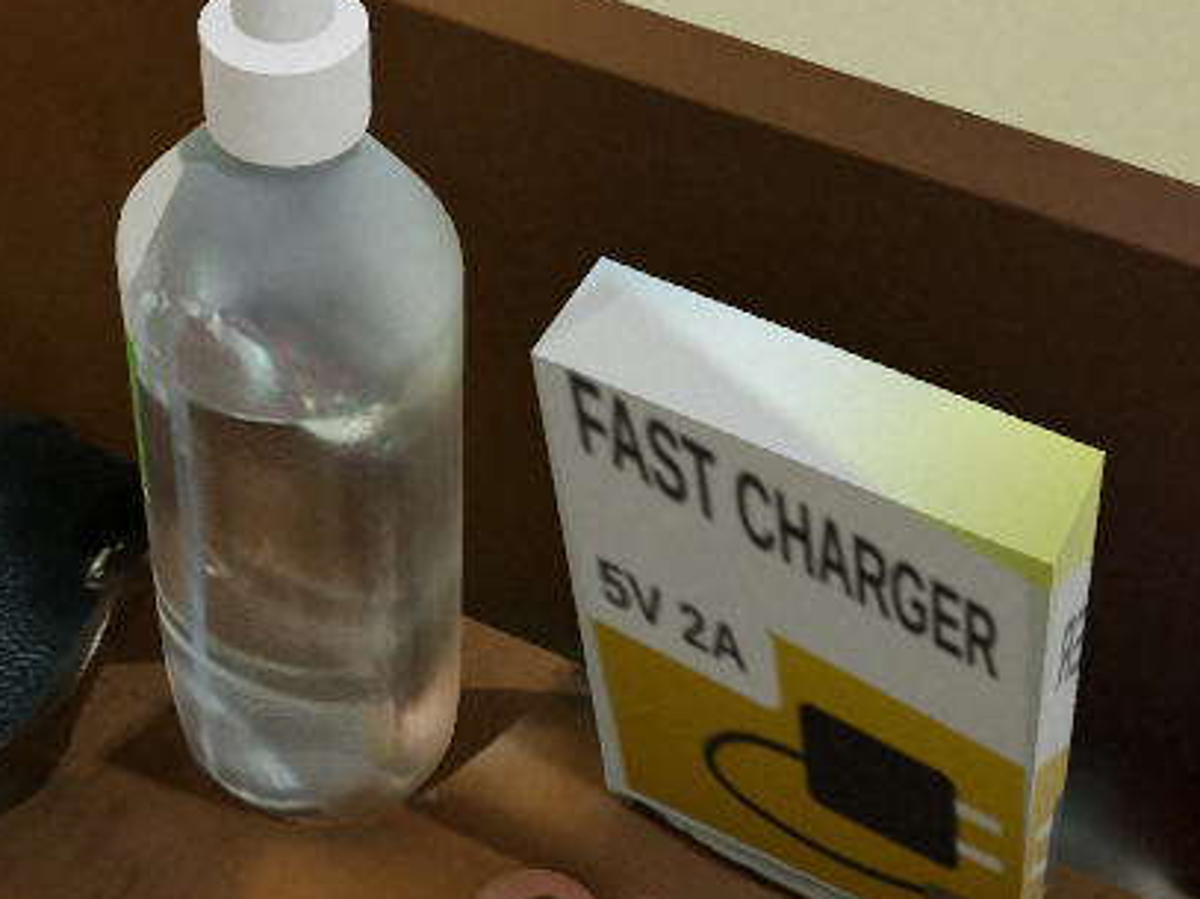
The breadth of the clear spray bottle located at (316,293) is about 2.2 inches.
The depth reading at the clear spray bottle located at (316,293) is 14.5 inches.
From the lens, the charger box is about 14.2 inches away.
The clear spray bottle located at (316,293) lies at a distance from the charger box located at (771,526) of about 3.1 inches.
